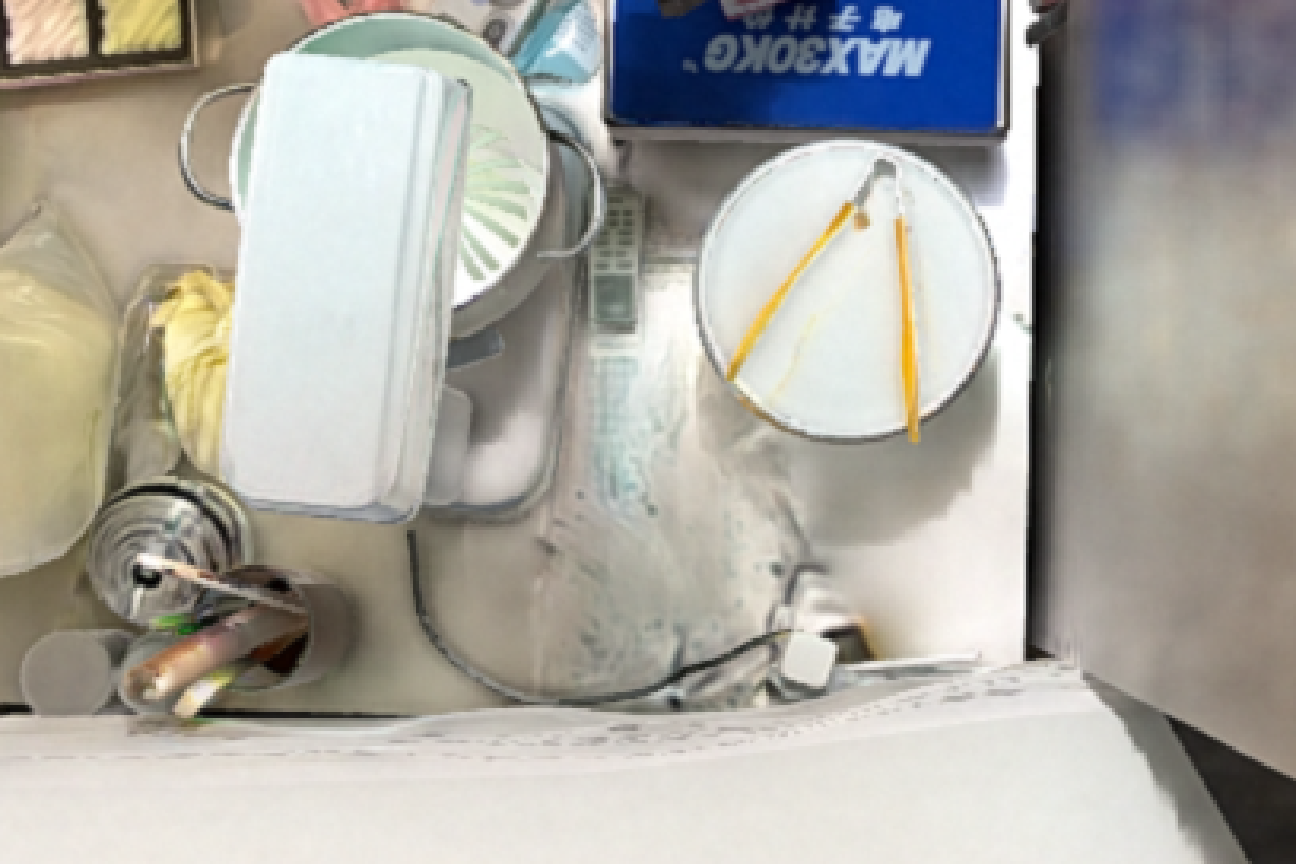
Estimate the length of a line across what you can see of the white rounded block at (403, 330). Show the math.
Real size ≈ 31.0 cm
Opposite edges: (382, 523), (432, 69)
Size in the image = sqrt((432 - 382)^2 + (523 - 69)^2) = 457 px
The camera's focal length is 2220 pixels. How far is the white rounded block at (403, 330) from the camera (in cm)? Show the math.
Depth = focal length * real size / size in the image = 2220 * 31.0 / 457 = 150.6 cm
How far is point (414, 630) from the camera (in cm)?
186.6
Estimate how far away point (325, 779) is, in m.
1.33
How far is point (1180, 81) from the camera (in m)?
1.08
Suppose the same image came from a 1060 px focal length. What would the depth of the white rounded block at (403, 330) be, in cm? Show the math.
Depth = focal length * real size / size in the image = 1060 * 31.0 / 457 = 71.9 cm
